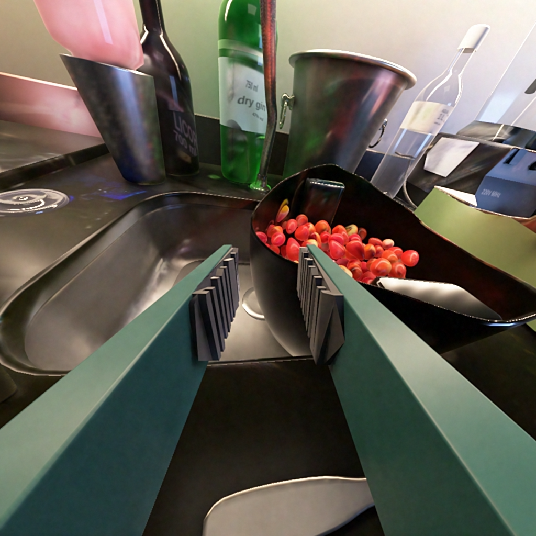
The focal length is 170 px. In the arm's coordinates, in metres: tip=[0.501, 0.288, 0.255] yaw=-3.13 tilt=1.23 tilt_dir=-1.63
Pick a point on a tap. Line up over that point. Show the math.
Tap: at (258, 186)
Going straight down, the gripper lands at: (243, 378)
Gap right in the picture ≈ -0.016 m (as if seen from straight overhead; perspective puts the point's pixel right of the landing spot)
Gap up in the picture ≈ 0.342 m
Picture right, in the arm's axes = (cos(yaw), sin(yaw)) = (cos(-3.13), sin(-3.13)) = (-1.000, -0.012)
Picture up, in the arm's axes = (-sin(yaw), cos(yaw)) = (0.012, -1.000)
Move = gap right * picture right + gap up * picture up = -0.016 * (-1.000, -0.012) + 0.342 * (0.012, -1.000) = (0.020, -0.342) m
New position = tip + move = (0.501, 0.288) + (0.020, -0.342) = (0.521, -0.054) m
Distance to move = sqrt(0.020^2 + (-0.342)^2) = 0.343 m
Already lined up (within 0.02 m)? 0.343 >= 0.02, so no
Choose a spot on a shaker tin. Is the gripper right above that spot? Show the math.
Shaker tin: at (129, 118)
Going straight down, the gripper lands at: (243, 378)
Gap right in the picture ≈ -0.211 m
Gap up in the picture ≈ 0.260 m
Picture right, in the arm's axes = (cos(yaw), sin(yaw)) = (cos(-3.13), sin(-3.13)) = (-1.000, -0.012)
Picture up, in the arm's axes = (-sin(yaw), cos(yaw)) = (0.012, -1.000)
Move = gap right * picture right + gap up * picture up = -0.211 * (-1.000, -0.012) + 0.260 * (0.012, -1.000) = (0.214, -0.257) m
New position = tip + move = (0.501, 0.288) + (0.214, -0.257) = (0.715, 0.031) m
Distance to move = sqrt(0.214^2 + (-0.257)^2) = 0.334 m
Lined up (within 0.02 m)? 0.334 >= 0.02, so no
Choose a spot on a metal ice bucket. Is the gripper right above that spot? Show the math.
Metal ice bucket: at (329, 110)
Going straight down, the gripper lands at: (243, 378)
Gap right in the picture ≈ 0.087 m
Gap up in the picture ≈ 0.326 m
Picture right, in the arm's axes = (cos(yaw), sin(yaw)) = (cos(-3.13), sin(-3.13)) = (-1.000, -0.012)
Picture up, in the arm's axes = (-sin(yaw), cos(yaw)) = (0.012, -1.000)
Move = gap right * picture right + gap up * picture up = 0.087 * (-1.000, -0.012) + 0.326 * (0.012, -1.000) = (-0.083, -0.327) m
New position = tip + move = (0.501, 0.288) + (-0.083, -0.327) = (0.418, -0.039) m
Distance to move = sqrt((-0.083)^2 + (-0.327)^2) = 0.337 m
Lined up (within 0.02 m)? 0.337 >= 0.02, so no
